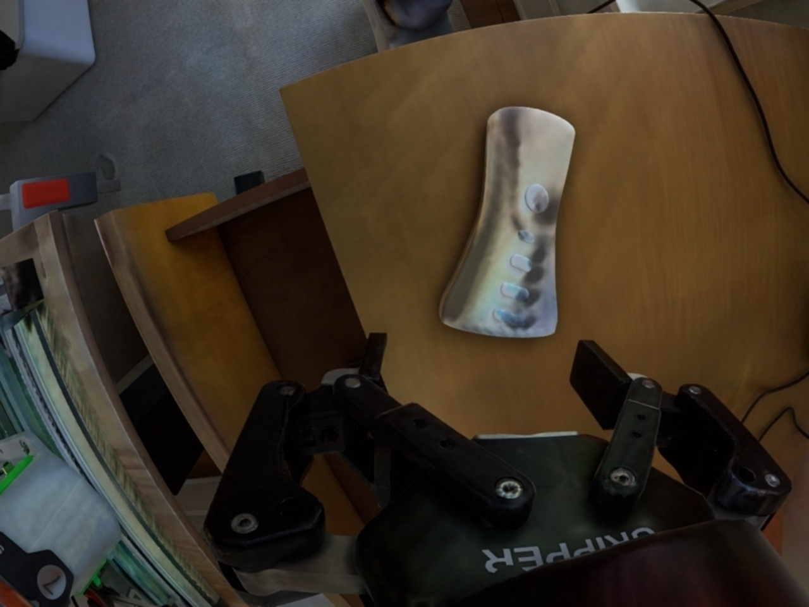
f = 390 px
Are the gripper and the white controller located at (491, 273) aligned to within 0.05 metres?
yep
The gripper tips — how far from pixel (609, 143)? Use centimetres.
The straight-line distance between the gripper tips and pixel (609, 143) is 13.9 centimetres.
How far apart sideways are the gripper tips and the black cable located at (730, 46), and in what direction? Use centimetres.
With respect to the gripper tips, the lateral displacement of the black cable located at (730, 46) is 18.8 centimetres right.
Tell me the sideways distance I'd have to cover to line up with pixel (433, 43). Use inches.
Relative to the jaws, the side-to-side position of pixel (433, 43) is 0.7 inches left.
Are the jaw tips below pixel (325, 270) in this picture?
Yep.
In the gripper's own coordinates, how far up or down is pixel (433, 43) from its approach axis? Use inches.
The gripper's vertical error to pixel (433, 43), expressed in its own frame, is 5.7 inches up.
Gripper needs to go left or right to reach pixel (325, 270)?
From the hand's current position, pixel (325, 270) is to the left.
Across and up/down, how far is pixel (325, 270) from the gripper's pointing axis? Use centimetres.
To center pixel (325, 270) on the tool axis, the gripper moves 12.4 centimetres left and 3.4 centimetres down.
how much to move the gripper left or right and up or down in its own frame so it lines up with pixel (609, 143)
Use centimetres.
The alignment correction needed for pixel (609, 143) in gripper coordinates is 8.2 centimetres right and 9.8 centimetres up.
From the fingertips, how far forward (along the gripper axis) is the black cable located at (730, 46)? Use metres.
Only counting the approach direction, the black cable located at (730, 46) is forward of the fingertip plane by 0.051 metres.
